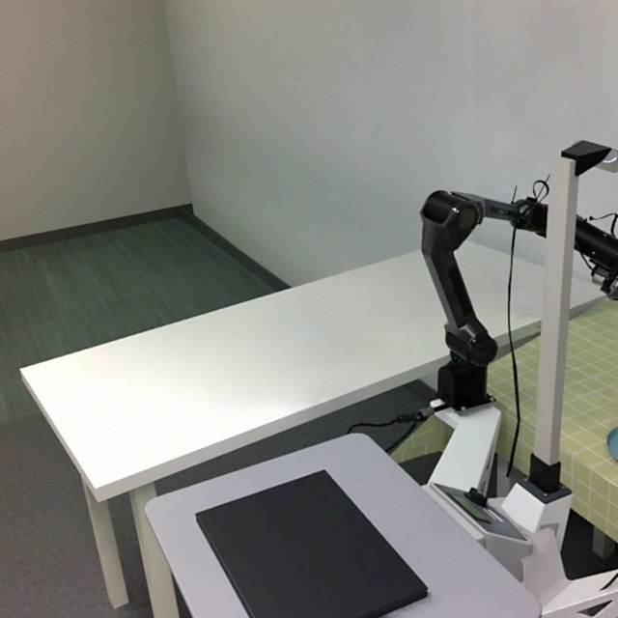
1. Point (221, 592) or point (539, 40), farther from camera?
Point (539, 40).
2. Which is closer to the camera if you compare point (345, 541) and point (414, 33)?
Point (345, 541).
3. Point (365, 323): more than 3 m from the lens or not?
Nope.
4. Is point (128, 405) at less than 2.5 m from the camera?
Yep.
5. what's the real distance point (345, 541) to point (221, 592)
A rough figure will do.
Around 0.2 m.
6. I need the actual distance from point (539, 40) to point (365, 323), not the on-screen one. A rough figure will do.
Around 0.9 m.
